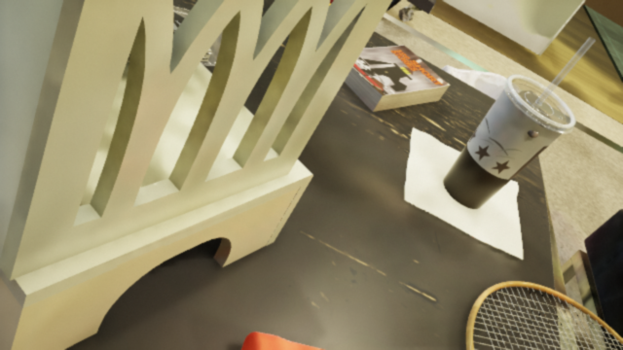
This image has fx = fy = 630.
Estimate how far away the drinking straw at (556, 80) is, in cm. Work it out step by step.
Real size ≈ 9.2 cm
Endpoints: (537, 104), (593, 38)
Apparent size = sqrt((593 - 537)^2 + (104 - 38)^2) = 87 px
Distance = focal length * real size / apparent size = 630 * 9.2 / 87 = 66.6 cm
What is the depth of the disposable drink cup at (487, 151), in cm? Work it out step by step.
Real size ≈ 6.9 cm
Endpoints: (470, 138), (517, 173)
Apparent size = sqrt((517 - 470)^2 + (173 - 138)^2) = 59 px
Distance = focal length * real size / apparent size = 630 * 6.9 / 59 = 73.7 cm
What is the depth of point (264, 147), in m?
0.440
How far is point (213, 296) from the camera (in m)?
0.506
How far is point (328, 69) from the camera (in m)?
0.425
